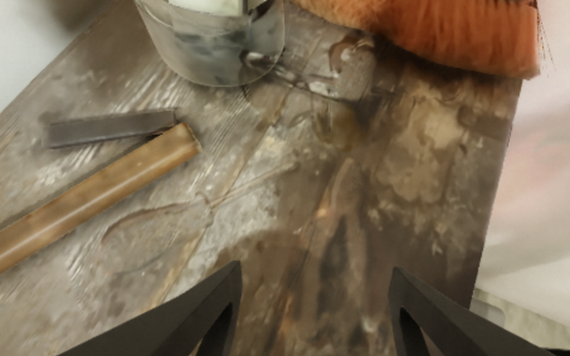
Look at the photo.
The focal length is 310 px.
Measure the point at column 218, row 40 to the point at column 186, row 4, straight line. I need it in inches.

1.5in

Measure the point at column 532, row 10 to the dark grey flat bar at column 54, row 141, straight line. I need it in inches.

21.0in

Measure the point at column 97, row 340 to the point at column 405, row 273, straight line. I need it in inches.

3.3in

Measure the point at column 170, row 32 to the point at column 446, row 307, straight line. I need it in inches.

13.7in

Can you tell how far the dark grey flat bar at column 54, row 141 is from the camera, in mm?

372mm

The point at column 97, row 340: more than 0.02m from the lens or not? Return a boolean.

true

